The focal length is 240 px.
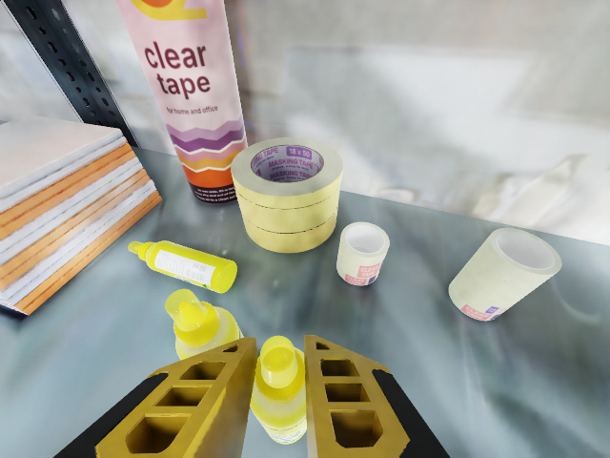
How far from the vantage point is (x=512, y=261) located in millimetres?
173

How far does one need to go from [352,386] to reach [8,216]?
30.6cm

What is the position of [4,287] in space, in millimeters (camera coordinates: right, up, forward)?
(-263, -51, 207)

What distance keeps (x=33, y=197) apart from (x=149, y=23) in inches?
7.36

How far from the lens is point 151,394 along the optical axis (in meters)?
0.063

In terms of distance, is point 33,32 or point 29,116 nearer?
point 29,116

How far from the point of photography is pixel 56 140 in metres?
0.257

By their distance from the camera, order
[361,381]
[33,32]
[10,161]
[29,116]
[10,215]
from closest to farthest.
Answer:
[361,381], [10,215], [10,161], [29,116], [33,32]

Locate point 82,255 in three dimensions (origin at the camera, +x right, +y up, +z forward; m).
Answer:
(-0.244, -0.029, 0.259)

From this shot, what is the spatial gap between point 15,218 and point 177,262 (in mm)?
139

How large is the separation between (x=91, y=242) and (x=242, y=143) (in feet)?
0.685

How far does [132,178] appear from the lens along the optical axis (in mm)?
299

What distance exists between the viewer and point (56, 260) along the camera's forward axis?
0.784ft

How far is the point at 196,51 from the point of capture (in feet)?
0.715

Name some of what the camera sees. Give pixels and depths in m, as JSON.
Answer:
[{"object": "exercise book", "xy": [67, 141], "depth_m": 0.255}]

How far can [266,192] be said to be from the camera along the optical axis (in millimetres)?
220

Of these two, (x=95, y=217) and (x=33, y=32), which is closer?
(x=95, y=217)

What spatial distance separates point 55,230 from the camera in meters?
0.234
